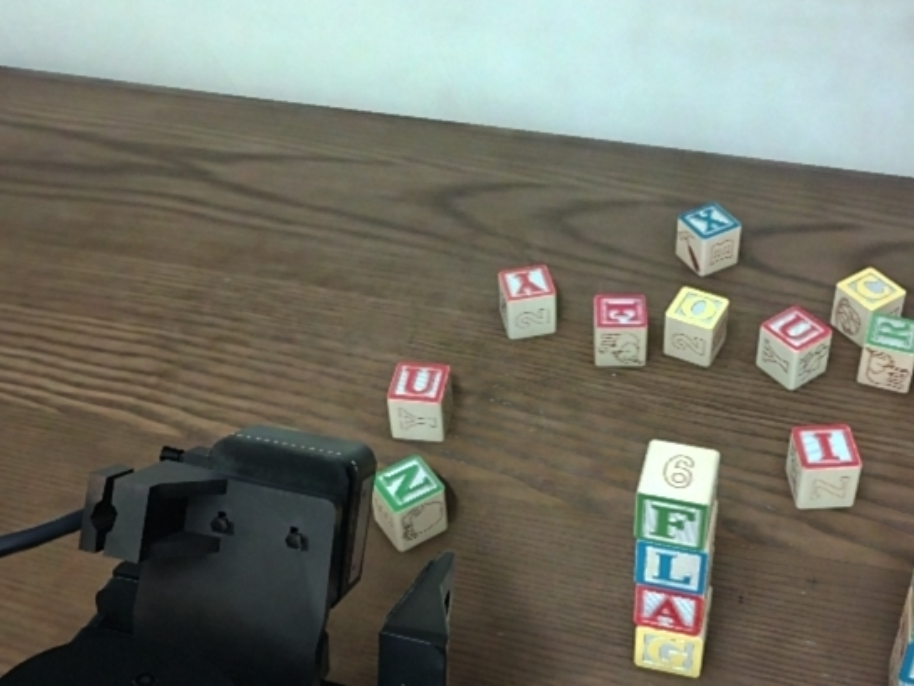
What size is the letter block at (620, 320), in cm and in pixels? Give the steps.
True size ≈ 4.1 cm
Endpoints: (620, 295), (620, 365)
Apparent size = 365 - 295 = 70 px
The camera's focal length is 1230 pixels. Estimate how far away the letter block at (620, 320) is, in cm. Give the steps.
Distance = focal length · true size / apparent size = 1230 · 4.1 / 70 = 72.0 cm
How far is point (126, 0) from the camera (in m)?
0.95
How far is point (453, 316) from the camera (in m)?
0.77
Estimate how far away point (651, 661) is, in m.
0.57
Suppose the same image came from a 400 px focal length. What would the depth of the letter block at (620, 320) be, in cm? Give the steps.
Distance = focal length · true size / apparent size = 400 · 4.1 / 70 = 23.4 cm
